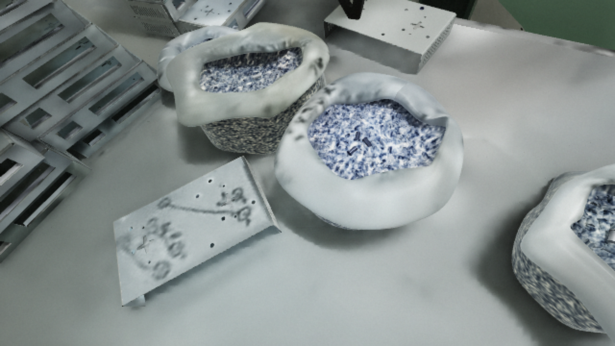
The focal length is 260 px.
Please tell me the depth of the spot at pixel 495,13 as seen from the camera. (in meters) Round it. 0.83
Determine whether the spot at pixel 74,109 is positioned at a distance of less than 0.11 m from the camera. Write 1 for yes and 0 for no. 0
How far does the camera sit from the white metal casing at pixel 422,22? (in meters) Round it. 0.30
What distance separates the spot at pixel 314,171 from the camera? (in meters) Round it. 0.19
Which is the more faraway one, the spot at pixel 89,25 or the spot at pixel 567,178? spot at pixel 89,25
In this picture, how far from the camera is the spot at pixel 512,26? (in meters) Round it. 0.85
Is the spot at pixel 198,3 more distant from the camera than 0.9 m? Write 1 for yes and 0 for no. 0
